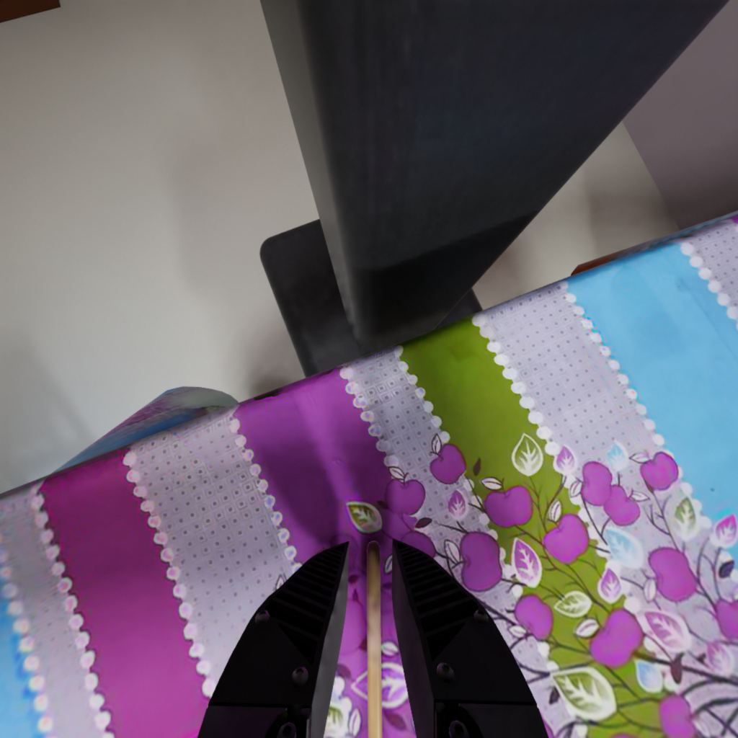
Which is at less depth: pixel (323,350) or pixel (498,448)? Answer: pixel (498,448)
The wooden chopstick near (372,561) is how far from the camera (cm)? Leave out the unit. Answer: 11.3
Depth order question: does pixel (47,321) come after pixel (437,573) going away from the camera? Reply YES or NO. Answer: YES.
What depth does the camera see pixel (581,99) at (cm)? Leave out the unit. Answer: 10.6
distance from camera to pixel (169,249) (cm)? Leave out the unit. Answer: 86.9
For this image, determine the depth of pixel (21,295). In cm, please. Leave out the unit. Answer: 84.4
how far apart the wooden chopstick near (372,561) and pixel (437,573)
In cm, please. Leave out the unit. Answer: 3.5
